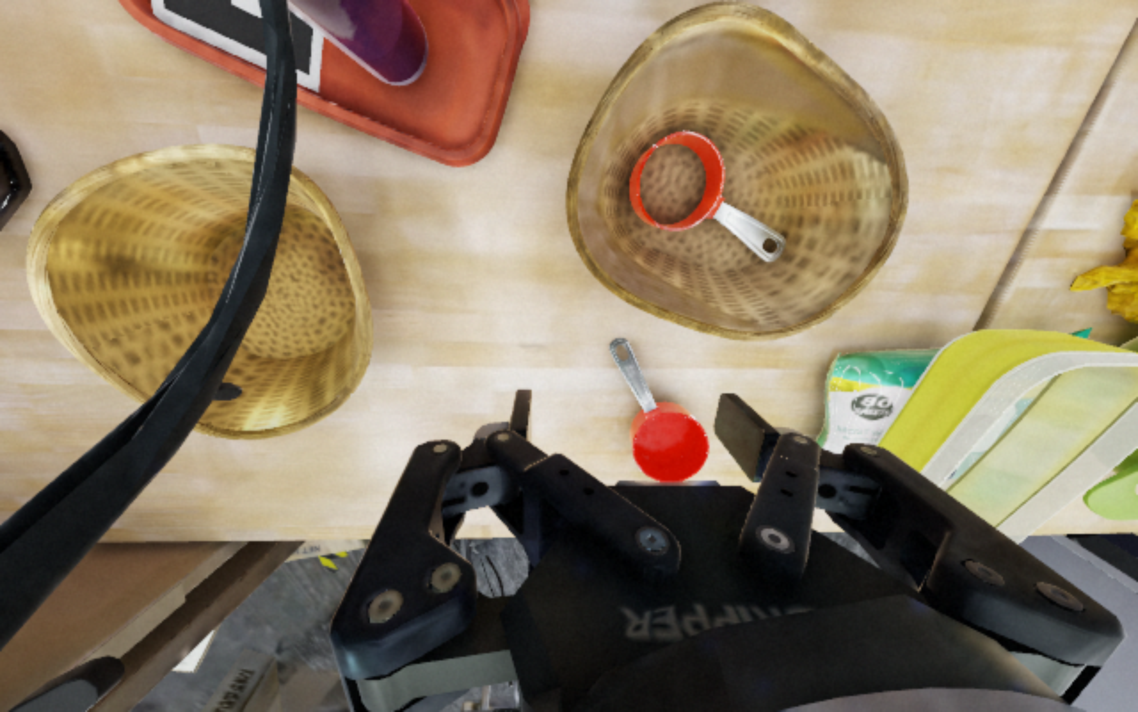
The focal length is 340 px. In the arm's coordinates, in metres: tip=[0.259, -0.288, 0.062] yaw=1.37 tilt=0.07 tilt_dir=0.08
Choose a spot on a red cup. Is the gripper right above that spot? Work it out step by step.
Red cup: pixel (713, 178)
Spot straight below the gripper: (588, 312)
Gap right in the picture ≈ 0.084 m
Gap up in the picture ≈ 0.110 m
Picture right, in the arm's axes = (cos(yaw), sin(yaw)) = (cos(1.37), sin(1.37)) = (0.199, 0.980)
Picture up, in the arm's axes = (-sin(yaw), cos(yaw)) = (-0.980, 0.199)
Move = gap right * picture right + gap up * picture up = 0.084 * (0.199, 0.980) + 0.110 * (-0.980, 0.199) = (-0.091, 0.104) m
Target = tip + move = (0.259, -0.288) + (-0.091, 0.104) = (0.168, -0.184) m
Distance to move = sqrt((-0.091)^2 + 0.104^2) = 0.138 m
Lined up (within 0.02 m)? 0.138 >= 0.02, so no
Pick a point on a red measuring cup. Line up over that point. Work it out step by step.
Red measuring cup: pixel (673, 440)
Spot straight below the gripper: (588, 312)
Gap right in the picture ≈ 0.095 m
Gap up in the picture ≈ -0.134 m
Picture right, in the arm's axes = (cos(yaw), sin(yaw)) = (cos(1.37), sin(1.37)) = (0.199, 0.980)
Picture up, in the arm's axes = (-sin(yaw), cos(yaw)) = (-0.980, 0.199)
Move = gap right * picture right + gap up * picture up = 0.095 * (0.199, 0.980) + (-0.134) * (-0.980, 0.199) = (0.150, 0.066) m
Target = tip + move = (0.259, -0.288) + (0.150, 0.066) = (0.409, -0.222) m
Distance to move = sqrt(0.150^2 + 0.066^2) = 0.164 m
Lined up before the move (within 0.02 m)? 0.164 >= 0.02, so no
